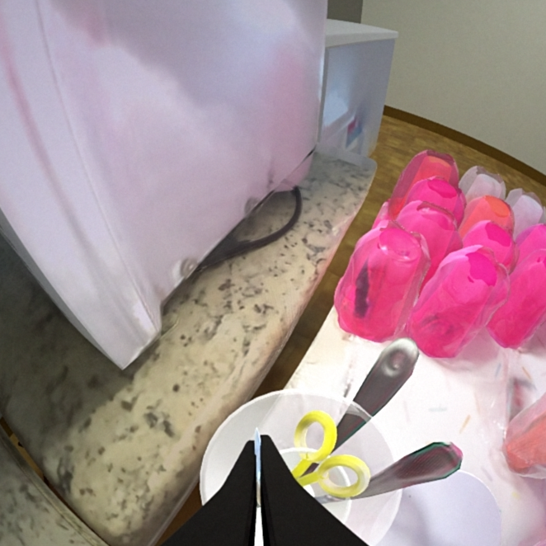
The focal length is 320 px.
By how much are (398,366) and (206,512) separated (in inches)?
4.91

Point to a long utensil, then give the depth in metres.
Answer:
(399, 360), 0.148 metres

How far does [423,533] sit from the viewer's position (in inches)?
7.00

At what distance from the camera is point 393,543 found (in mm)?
174

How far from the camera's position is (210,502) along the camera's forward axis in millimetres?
56

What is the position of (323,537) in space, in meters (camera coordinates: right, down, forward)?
(0.010, 0.046, 0.041)

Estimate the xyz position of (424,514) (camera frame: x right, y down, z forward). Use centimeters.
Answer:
(13.1, 20.0, 18.9)

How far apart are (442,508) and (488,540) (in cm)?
6.9

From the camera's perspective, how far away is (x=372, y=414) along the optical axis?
6.29 inches

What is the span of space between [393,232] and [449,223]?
0.081m

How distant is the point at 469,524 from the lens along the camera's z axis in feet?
0.582

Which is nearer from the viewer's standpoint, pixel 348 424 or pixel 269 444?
pixel 269 444

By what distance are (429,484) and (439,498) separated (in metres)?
0.018

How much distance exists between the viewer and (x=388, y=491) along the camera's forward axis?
0.447 ft

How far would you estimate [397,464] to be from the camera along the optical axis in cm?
13.8

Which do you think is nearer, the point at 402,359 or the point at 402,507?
the point at 402,359

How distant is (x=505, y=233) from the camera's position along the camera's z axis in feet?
1.013

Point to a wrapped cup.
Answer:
(461, 304)

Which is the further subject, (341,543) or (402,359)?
(402,359)
